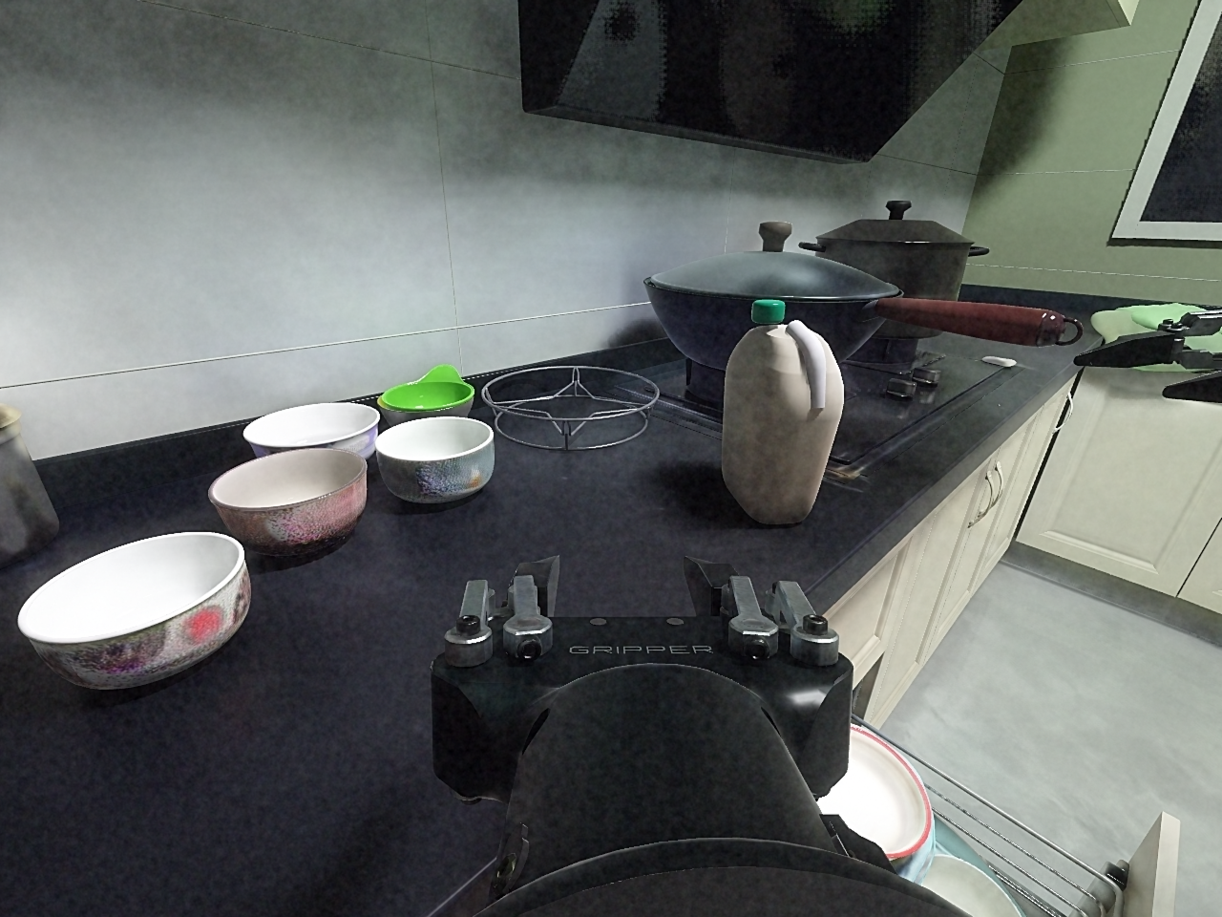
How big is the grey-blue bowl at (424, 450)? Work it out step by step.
Real size ~ 10.7 cm
Edge pixels: (379, 468), (494, 451)
Apparent size = sqrt((494 - 379)**2 + (468 - 451)**2) = 116 px
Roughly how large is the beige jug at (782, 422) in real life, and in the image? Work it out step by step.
Real size ~ 17.8 cm
Edge pixels: (778, 524), (787, 324)
Apparent size = sqrt((787 - 778)**2 + (524 - 324)**2) = 200 px
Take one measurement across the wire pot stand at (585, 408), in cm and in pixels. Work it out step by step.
Real size ~ 21.9 cm
Edge pixels: (490, 408), (652, 408)
Apparent size = 652 - 490 = 162 px
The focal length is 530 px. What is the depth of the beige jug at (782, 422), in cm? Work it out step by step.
Distance from the camera = focal length * real size / apparent size = 530 * 17.8 / 200 = 47.2 cm
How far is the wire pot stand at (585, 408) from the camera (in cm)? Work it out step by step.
Distance from the camera = focal length * real size / apparent size = 530 * 21.9 / 162 = 71.6 cm
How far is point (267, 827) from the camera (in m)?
0.25
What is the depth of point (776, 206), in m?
1.14
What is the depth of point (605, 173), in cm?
81.3
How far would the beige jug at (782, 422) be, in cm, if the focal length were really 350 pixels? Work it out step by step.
Distance from the camera = focal length * real size / apparent size = 350 * 17.8 / 200 = 31.1 cm
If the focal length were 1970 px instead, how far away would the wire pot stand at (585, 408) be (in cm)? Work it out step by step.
Distance from the camera = focal length * real size / apparent size = 1970 * 21.9 / 162 = 266.3 cm
